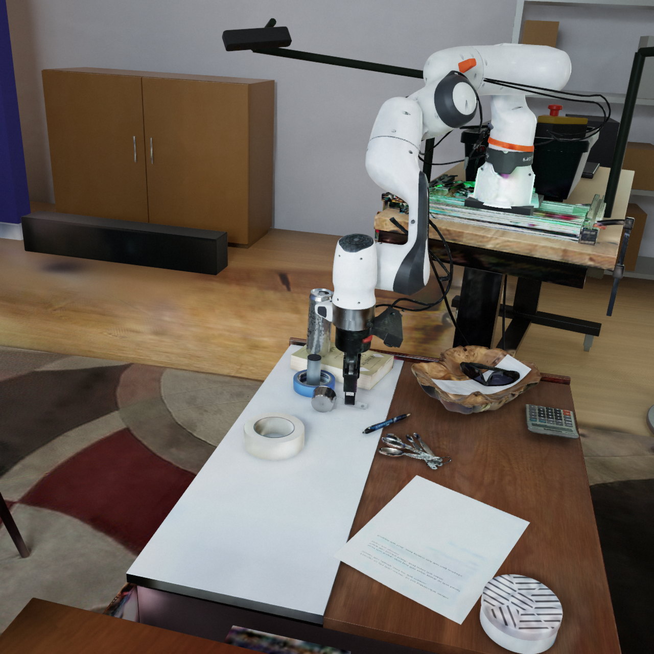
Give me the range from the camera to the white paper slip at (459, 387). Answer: 61.4 inches.
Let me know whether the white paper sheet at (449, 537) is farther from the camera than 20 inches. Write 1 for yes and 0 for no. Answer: 1
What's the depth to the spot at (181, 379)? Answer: 95.4 inches.
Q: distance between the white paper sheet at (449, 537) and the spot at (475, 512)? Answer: 3.5 inches.
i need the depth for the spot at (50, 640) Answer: 28.2 inches.
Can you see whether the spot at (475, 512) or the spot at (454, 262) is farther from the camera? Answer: The spot at (454, 262).
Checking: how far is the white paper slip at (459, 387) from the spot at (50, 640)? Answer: 41.1 inches.
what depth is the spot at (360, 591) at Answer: 39.6 inches.
